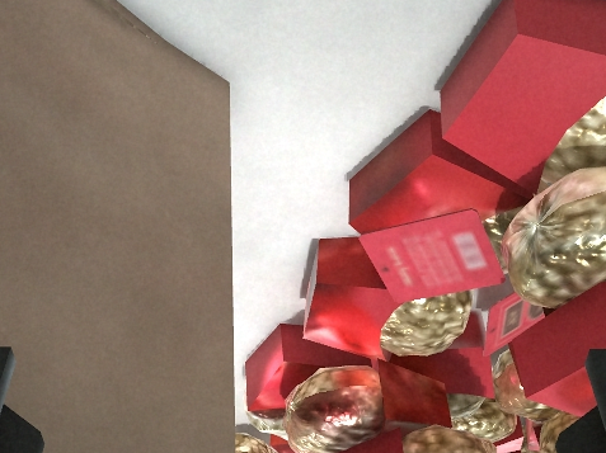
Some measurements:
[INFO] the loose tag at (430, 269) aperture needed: 5.6 cm
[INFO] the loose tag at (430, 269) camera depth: 40.5 cm
